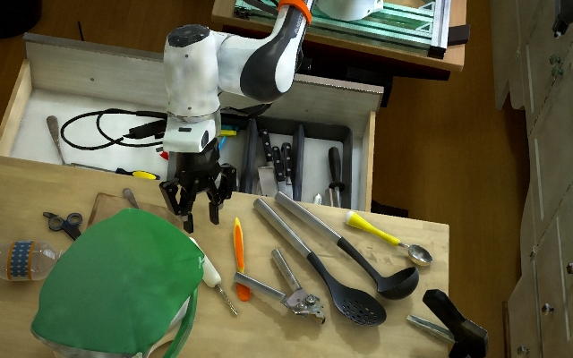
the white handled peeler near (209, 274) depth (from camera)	6.2 feet.
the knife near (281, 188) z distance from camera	7.4 feet.
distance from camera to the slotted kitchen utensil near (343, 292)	6.2 feet.
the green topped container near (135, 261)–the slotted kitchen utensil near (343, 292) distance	1.5 feet.
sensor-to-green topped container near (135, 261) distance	5.3 feet.
